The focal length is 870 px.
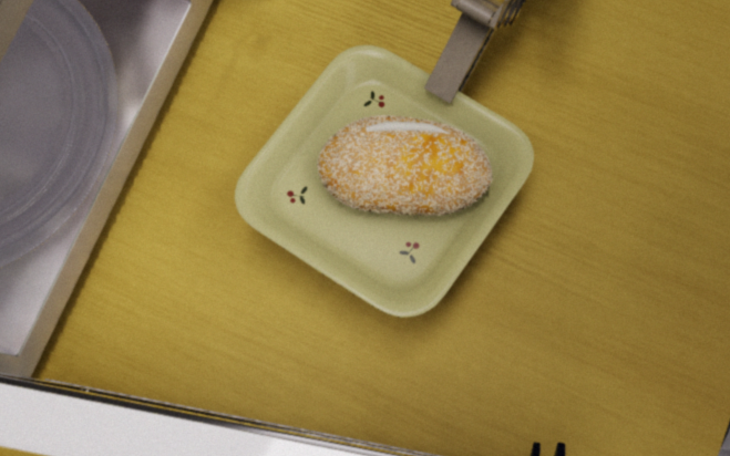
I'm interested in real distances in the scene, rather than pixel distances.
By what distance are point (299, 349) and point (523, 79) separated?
265mm

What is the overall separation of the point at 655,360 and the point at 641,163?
145 mm

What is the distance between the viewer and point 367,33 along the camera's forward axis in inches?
26.66

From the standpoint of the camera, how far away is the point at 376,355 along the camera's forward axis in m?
0.62

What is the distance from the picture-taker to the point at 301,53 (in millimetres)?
675

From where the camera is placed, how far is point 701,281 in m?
0.62

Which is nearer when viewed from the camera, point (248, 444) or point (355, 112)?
point (248, 444)

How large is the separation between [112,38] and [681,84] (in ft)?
1.39

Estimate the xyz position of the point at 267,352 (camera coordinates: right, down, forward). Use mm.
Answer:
(-70, 89, 621)

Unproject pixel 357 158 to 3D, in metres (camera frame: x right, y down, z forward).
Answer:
(-0.005, -0.043, 0.541)

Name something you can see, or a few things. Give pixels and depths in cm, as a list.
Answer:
- coconut bun (402, 159): 53.6 cm

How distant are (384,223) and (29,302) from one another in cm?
24.7

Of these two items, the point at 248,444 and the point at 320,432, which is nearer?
the point at 248,444

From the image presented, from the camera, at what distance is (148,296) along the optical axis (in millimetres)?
634

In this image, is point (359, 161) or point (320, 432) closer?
point (359, 161)

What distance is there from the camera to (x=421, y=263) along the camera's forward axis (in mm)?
561

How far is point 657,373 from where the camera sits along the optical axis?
0.61m

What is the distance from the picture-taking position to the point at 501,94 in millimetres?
661
